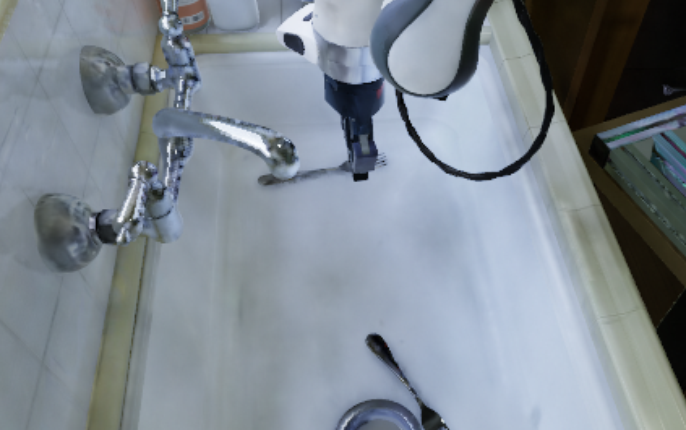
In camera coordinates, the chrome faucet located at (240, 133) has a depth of 0.521m.
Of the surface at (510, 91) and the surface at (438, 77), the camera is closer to the surface at (438, 77).
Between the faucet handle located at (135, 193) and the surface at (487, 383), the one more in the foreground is the faucet handle located at (135, 193).
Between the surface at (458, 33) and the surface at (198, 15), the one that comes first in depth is the surface at (458, 33).
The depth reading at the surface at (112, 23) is 0.781m.
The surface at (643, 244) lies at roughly 1.803m from the camera.
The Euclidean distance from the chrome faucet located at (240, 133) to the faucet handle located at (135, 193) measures 0.096m.
